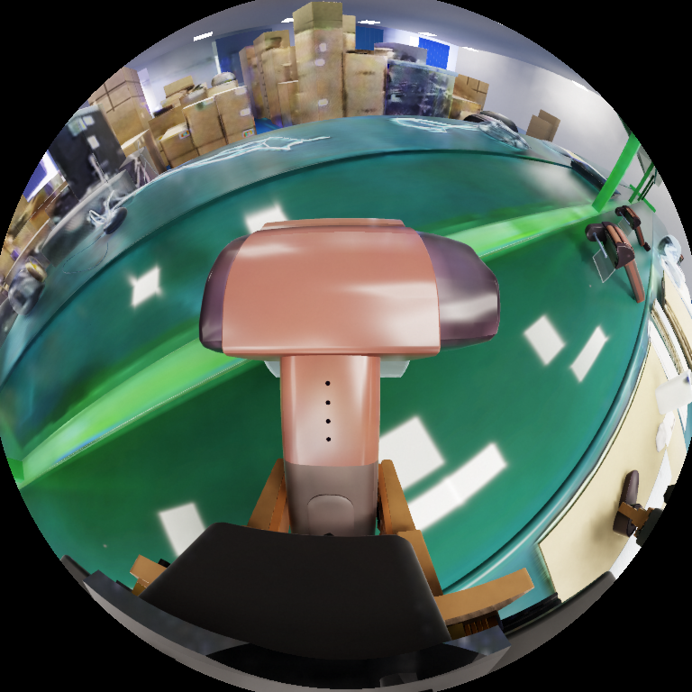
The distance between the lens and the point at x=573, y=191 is 575 mm.
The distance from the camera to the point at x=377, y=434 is 69 mm.
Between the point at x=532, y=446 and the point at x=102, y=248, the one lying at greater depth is the point at x=102, y=248.
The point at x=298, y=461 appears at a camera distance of 65 mm.
